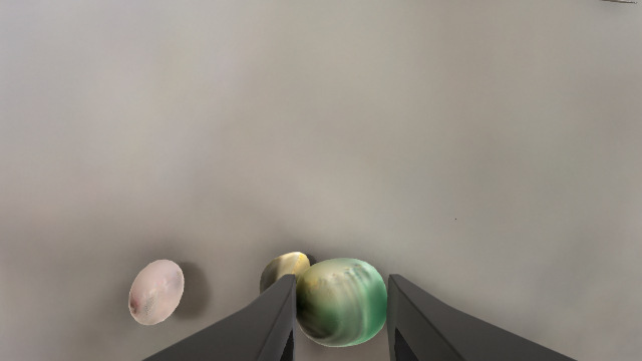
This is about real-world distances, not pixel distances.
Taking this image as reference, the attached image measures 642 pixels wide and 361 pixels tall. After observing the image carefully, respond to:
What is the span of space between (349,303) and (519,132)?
60 mm

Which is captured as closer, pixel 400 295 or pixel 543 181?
pixel 400 295

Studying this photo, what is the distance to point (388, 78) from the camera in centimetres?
13.5

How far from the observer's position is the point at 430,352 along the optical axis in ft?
0.303

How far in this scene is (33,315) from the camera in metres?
0.161

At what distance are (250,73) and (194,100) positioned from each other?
1.5cm

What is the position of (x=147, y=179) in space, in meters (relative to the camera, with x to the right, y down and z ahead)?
(-0.046, 0.000, 0.144)

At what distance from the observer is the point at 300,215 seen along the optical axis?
0.480ft

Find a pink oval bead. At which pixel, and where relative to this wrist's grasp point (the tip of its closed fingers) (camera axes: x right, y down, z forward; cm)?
(147,304), offset (-4.9, 0.1, -0.3)

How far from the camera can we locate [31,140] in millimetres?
140

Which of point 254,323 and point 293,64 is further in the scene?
point 293,64

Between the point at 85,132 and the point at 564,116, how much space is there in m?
0.120

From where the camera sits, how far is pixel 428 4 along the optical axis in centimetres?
12.9

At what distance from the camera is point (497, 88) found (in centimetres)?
13.2

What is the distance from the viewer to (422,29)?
0.430ft

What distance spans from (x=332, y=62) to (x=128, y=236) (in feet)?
0.243

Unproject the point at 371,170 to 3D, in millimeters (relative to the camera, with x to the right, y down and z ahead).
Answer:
(13, -3, 143)
